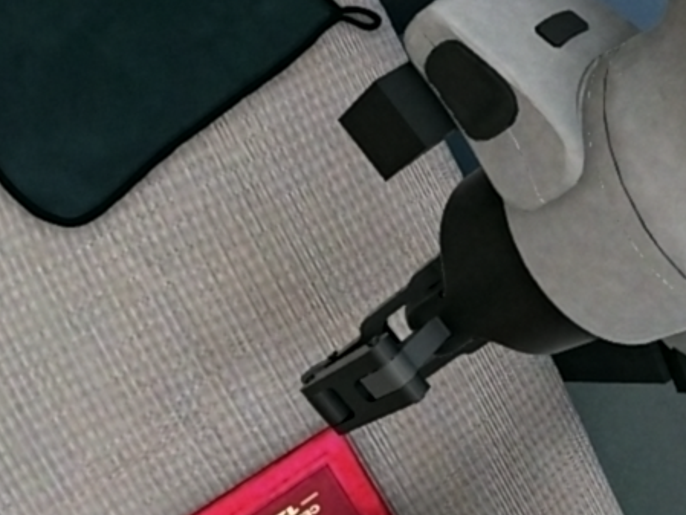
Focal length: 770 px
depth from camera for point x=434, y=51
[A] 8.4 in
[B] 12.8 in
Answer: A
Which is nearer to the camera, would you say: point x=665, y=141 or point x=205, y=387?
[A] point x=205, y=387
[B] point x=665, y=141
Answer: B
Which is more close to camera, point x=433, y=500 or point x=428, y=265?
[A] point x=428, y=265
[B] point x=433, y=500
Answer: A
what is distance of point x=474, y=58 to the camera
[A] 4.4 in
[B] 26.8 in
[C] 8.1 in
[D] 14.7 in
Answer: C
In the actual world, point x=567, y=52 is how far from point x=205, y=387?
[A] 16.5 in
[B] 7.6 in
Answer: A
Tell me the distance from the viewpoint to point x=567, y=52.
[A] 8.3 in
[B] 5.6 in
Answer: A
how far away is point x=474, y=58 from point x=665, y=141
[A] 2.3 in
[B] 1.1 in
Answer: A
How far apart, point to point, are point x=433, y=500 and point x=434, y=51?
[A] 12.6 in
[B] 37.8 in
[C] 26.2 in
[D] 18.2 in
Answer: D
